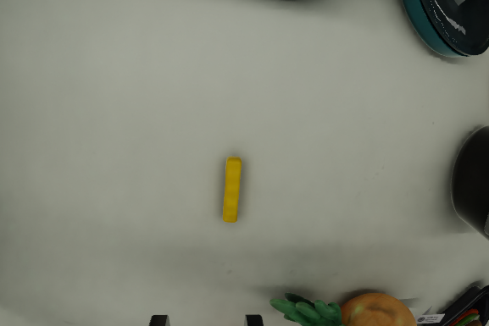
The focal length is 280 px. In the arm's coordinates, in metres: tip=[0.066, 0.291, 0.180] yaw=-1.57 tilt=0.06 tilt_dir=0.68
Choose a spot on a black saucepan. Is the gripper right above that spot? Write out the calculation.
Black saucepan: at (484, 194)
Spot straight below the gripper: (216, 213)
Error right in the picture ≈ 0.231 m
Error up in the picture ≈ 0.027 m
Picture right, in the arm's axes = (cos(yaw), sin(yaw)) = (cos(-1.57), sin(-1.57)) = (0.001, -1.000)
Picture up, in the arm's axes = (-sin(yaw), cos(yaw)) = (1.000, 0.001)
Move = error right × picture right + error up × picture up = 0.231 × (0.001, -1.000) + 0.027 × (1.000, 0.001) = (0.027, -0.231) m
New position = tip + move = (0.066, 0.291) + (0.027, -0.231) = (0.093, 0.060) m
Length of the move = √(0.027² + (-0.231)²) = 0.233 m
Lined up (within 0.02 m)? 0.233 ≥ 0.02, so no
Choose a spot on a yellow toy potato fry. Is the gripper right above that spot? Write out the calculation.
Yellow toy potato fry: at (233, 167)
Spot straight below the gripper: (216, 213)
Error right in the picture ≈ 0.013 m
Error up in the picture ≈ 0.043 m
Picture right, in the arm's axes = (cos(yaw), sin(yaw)) = (cos(-1.57), sin(-1.57)) = (0.001, -1.000)
Picture up, in the arm's axes = (-sin(yaw), cos(yaw)) = (1.000, 0.001)
Move = error right × picture right + error up × picture up = 0.013 × (0.001, -1.000) + 0.043 × (1.000, 0.001) = (0.043, -0.013) m
New position = tip + move = (0.066, 0.291) + (0.043, -0.013) = (0.109, 0.278) m
Length of the move = √(0.043² + (-0.013)²) = 0.045 m
Lined up (within 0.02 m)? 0.045 ≥ 0.02, so no
